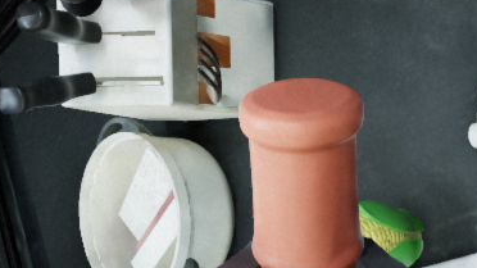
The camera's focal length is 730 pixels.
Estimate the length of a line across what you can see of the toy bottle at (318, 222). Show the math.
Physical size ≈ 2.6 cm
Edge pixels: (254, 222), (359, 222)
Size in the image = 359 - 254 = 105 px
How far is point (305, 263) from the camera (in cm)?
17.7
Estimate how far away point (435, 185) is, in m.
0.403
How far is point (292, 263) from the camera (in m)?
0.178
